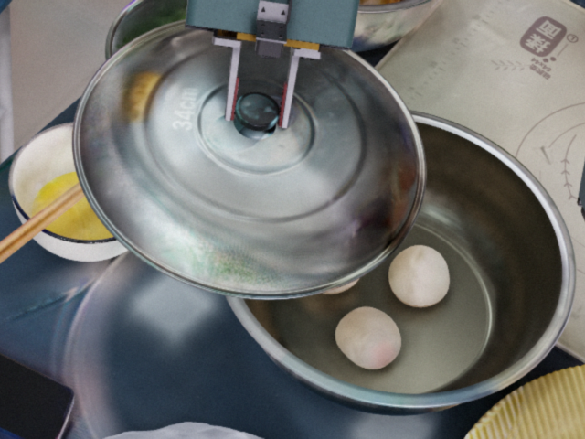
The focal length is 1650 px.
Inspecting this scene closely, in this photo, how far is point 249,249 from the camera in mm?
1453

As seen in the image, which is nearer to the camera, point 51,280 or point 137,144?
point 137,144

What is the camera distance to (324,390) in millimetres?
1504

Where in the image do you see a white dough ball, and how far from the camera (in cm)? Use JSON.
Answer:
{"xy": [374, 332], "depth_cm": 157.0}

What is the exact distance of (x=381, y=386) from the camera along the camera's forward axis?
1577mm

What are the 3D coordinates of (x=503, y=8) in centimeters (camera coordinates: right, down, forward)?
(24.5, -24.5, 191.4)

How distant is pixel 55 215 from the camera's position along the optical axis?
1549mm

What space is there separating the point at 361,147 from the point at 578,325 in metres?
0.304

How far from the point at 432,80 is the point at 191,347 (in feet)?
1.480

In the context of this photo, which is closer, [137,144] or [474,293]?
[137,144]

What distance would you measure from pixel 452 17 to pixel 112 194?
1.905 feet

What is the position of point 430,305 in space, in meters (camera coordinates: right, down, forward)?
(0.136, 0.085, 1.626)

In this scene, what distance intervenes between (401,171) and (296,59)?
0.148 metres

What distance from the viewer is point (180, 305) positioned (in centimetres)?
161.0

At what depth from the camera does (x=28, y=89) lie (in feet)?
9.156

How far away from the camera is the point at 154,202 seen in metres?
1.464

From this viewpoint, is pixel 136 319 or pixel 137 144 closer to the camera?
pixel 137 144

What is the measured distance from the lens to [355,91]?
1.574 metres

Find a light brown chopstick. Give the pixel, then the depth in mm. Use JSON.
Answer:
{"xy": [26, 225], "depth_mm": 1537}
